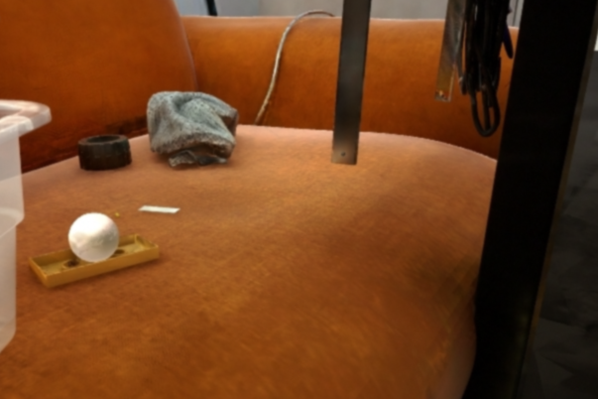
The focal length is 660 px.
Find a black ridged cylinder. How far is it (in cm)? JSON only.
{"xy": [111, 155], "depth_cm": 76.2}
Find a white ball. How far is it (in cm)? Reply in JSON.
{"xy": [96, 237], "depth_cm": 47.6}
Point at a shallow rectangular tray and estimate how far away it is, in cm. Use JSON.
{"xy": [132, 247], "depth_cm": 52.6}
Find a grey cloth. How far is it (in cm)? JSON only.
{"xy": [201, 133], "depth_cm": 75.5}
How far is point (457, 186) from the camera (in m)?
0.75
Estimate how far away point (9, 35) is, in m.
0.78
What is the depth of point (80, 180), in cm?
73.1
